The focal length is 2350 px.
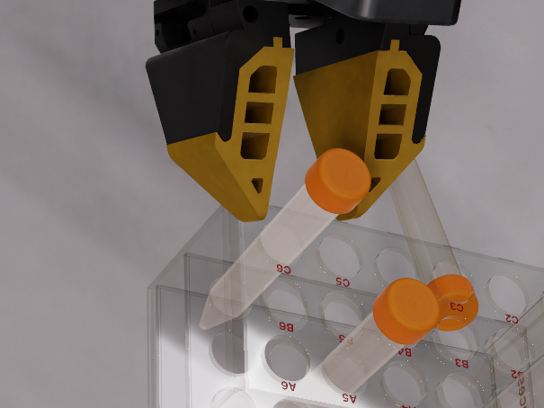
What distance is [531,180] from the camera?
1.026 m

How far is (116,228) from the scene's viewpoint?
91.3 cm

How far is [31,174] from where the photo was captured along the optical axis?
0.907m

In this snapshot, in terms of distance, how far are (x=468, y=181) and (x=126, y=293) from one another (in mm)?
182

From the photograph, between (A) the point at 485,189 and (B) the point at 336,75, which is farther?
(A) the point at 485,189

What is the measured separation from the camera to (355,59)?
83.8 cm

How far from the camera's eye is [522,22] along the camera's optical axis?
1070 millimetres

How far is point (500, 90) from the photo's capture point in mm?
1043

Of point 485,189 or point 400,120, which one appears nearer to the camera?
point 400,120

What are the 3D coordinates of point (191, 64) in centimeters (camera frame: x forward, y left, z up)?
(81.4, 2.8, 4.8)

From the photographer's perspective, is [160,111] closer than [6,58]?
Yes

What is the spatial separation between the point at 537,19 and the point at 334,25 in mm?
244

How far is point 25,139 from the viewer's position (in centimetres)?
91.4

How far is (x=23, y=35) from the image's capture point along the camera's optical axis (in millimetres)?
939

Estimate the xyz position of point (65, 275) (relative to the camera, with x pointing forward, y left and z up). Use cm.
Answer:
(89.1, 7.8, -2.7)

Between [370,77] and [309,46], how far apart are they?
4.5 centimetres

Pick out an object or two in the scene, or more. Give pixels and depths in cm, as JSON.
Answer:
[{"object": "orange capped tube", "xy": [281, 235], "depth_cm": 83.5}]

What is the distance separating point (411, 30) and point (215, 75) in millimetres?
76
